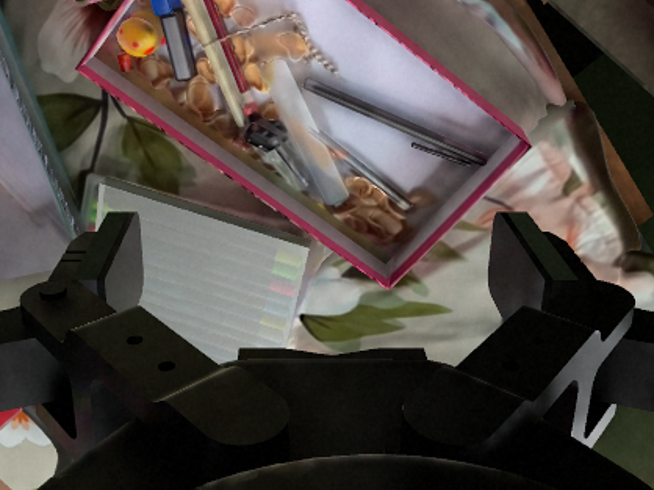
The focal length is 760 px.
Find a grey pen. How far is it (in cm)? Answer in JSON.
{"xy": [363, 105], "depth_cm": 55.4}
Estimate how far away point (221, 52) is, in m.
0.550
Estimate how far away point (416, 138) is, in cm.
56.6
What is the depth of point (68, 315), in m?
0.133
